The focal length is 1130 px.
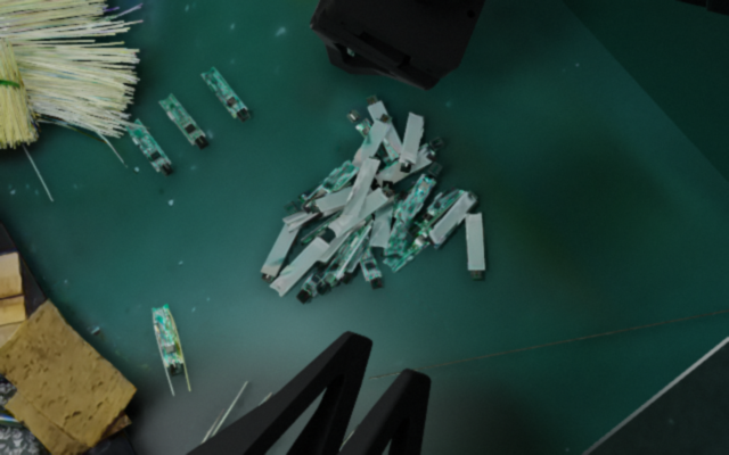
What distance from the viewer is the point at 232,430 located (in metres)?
0.376

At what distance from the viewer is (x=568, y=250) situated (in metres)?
0.581

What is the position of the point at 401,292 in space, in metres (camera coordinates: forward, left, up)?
(0.571, -0.019, -0.033)

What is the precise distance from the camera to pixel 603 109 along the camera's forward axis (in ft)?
1.995

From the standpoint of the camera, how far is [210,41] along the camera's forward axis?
61.5 centimetres

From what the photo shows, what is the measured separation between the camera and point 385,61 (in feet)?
1.749

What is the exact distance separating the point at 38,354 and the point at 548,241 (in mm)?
259

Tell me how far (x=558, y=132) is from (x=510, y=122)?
26 mm

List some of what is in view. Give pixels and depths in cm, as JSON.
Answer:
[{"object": "flat light-grey strip", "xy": [408, 142], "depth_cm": 59.1}, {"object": "loose circuit board", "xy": [212, 79], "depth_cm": 60.6}]

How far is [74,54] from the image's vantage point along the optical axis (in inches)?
23.36

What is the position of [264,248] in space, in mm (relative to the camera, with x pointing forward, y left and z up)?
(577, 51, -11)

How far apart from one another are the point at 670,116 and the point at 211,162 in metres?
0.246

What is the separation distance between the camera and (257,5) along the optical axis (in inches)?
24.54

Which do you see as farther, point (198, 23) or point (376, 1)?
point (198, 23)

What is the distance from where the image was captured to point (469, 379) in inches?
21.93

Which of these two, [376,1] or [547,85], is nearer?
[376,1]

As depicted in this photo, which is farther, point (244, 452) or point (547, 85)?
point (547, 85)
